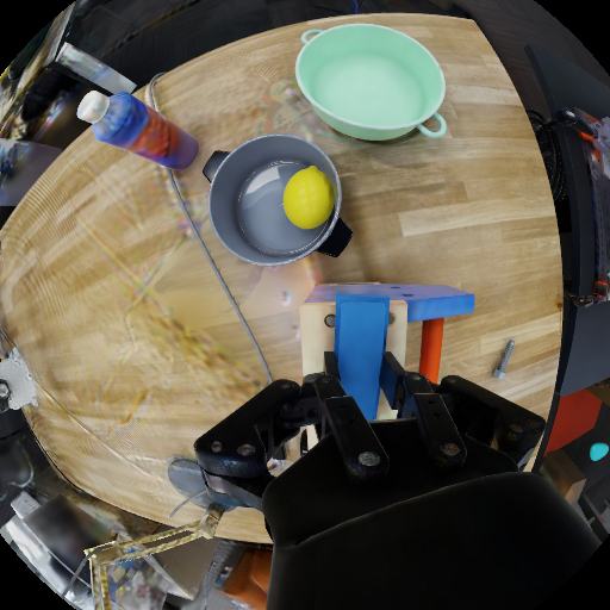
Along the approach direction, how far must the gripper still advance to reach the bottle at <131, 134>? 3.4 cm
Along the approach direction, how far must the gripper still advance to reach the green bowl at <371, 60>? 12.3 cm
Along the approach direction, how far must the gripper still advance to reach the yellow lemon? 8.1 cm
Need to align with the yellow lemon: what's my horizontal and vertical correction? left: 3.7 cm, up: 11.4 cm
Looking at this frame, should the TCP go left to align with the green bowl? no
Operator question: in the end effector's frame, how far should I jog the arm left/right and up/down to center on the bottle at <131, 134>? left: 19.0 cm, up: 18.9 cm
